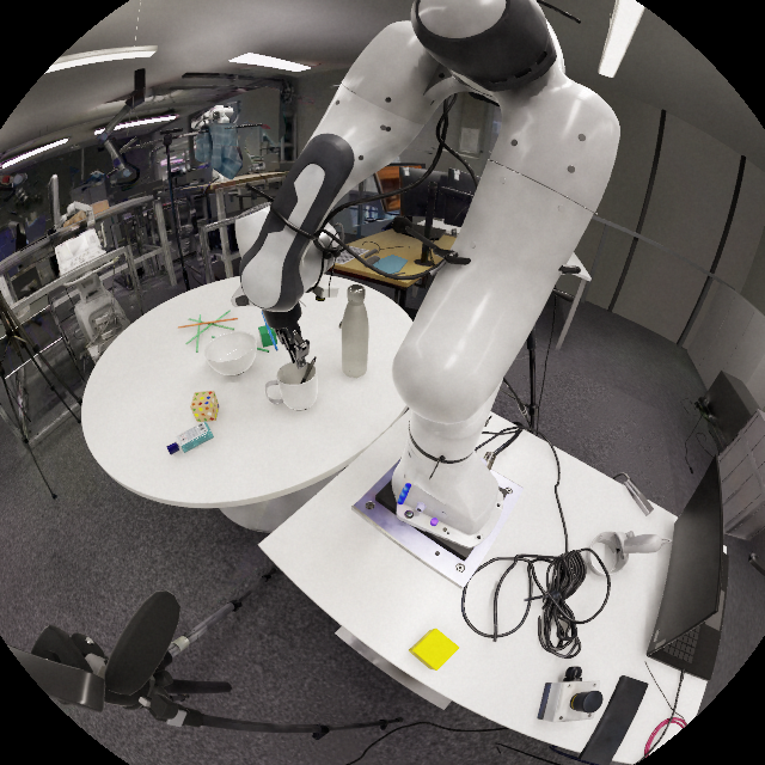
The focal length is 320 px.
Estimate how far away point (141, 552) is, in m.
0.98
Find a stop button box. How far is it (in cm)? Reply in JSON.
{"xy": [569, 686], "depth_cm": 25.5}
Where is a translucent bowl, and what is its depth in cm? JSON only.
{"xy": [234, 361], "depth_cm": 75.3}
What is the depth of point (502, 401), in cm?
191.2
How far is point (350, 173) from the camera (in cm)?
28.0
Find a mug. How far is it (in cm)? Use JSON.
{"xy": [291, 383], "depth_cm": 75.8}
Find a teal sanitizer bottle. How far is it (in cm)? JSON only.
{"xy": [187, 442], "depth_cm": 60.1}
